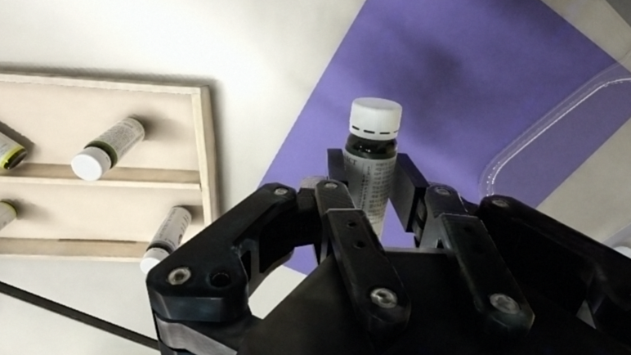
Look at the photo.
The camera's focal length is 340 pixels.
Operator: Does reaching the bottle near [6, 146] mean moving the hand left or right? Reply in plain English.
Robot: To line up with the bottle near [6, 146], the gripper must shift left.
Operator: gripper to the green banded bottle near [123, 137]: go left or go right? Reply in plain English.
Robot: Relative to the gripper, the green banded bottle near [123, 137] is on the left.
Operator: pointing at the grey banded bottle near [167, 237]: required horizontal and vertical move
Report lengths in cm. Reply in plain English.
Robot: Before approaching the grey banded bottle near [167, 237], the arm must first move 15.0 cm left and 10.8 cm down.
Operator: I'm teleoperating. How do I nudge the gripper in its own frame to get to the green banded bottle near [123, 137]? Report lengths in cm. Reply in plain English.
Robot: Measured from the fingertips in the tool frame, the green banded bottle near [123, 137] lies 17.3 cm left, 2.0 cm down and 9.7 cm forward.
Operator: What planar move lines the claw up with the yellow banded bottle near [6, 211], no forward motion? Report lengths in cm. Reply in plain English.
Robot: You point straight at the yellow banded bottle near [6, 211] after moving 31.9 cm left and 10.6 cm down.
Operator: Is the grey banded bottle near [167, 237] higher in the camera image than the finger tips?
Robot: No.
